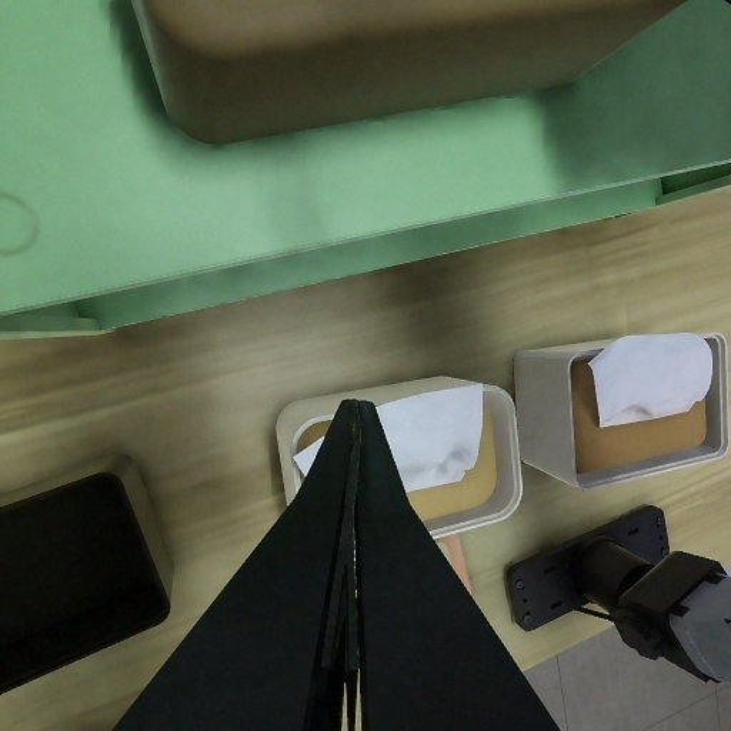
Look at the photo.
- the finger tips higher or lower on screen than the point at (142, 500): higher
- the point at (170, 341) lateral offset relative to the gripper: 16 centimetres left
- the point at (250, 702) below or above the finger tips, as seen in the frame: below
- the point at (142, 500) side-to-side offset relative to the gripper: 17 centimetres left
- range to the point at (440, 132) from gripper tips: 10 centimetres
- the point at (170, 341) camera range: 39 centimetres
